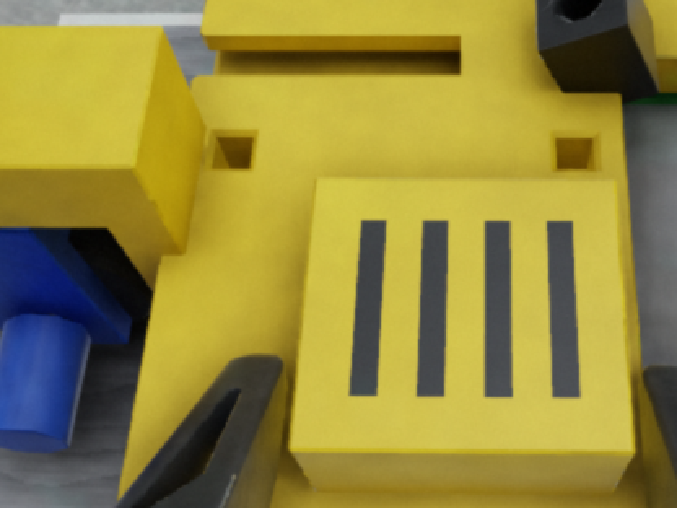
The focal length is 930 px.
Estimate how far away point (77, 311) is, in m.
0.119
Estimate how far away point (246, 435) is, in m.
0.084
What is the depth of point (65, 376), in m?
0.117
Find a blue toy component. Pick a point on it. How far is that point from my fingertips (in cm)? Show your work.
Where the fingertips would meet: at (473, 363), depth: about 9.6 cm
Blue toy component: at (41, 402), depth: about 11.3 cm
Forward = object depth - fingertip depth = 11.3 - 9.6 = 1.7 cm
Right of the fingertips: about -5.3 cm
Down from the fingertips: about 0.6 cm
Total distance = sqrt(forward^2 + right^2 + down^2) = sqrt(1.7^2 + (-5.3)^2 + 0.6^2) = 5.6 cm
